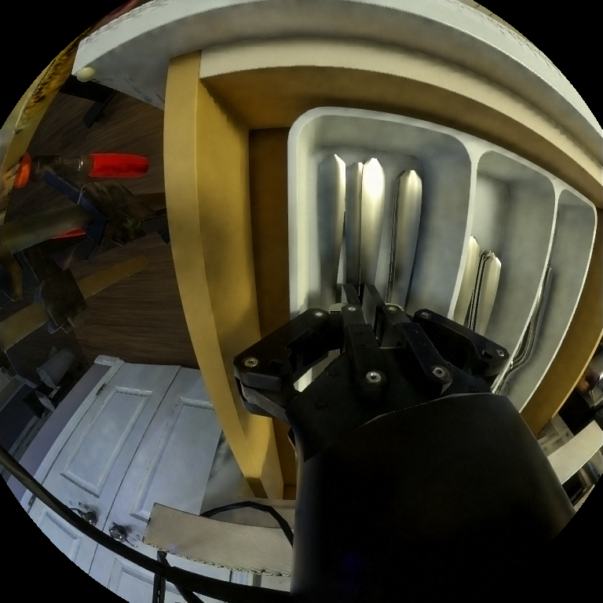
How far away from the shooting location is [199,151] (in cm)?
6.9

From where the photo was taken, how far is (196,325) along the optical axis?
96 millimetres

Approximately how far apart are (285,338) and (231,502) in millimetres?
171

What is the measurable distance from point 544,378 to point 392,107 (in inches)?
13.77

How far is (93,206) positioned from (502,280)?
30.3cm

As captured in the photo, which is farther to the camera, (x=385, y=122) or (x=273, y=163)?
(x=273, y=163)

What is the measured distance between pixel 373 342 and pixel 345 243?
8.7cm

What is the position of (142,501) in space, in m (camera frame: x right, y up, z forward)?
(-0.548, -0.689, 0.484)

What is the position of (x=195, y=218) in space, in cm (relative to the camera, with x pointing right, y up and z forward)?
(-3.8, 3.0, 7.7)

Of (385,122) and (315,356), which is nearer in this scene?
(385,122)

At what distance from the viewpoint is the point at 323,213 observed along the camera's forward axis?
15.0 cm

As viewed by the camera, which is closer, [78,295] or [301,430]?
[301,430]

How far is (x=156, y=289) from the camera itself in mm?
989

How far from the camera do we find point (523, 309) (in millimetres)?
136

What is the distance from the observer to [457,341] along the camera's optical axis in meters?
0.102

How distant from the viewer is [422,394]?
0.073 m

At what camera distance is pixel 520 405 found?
0.621 feet
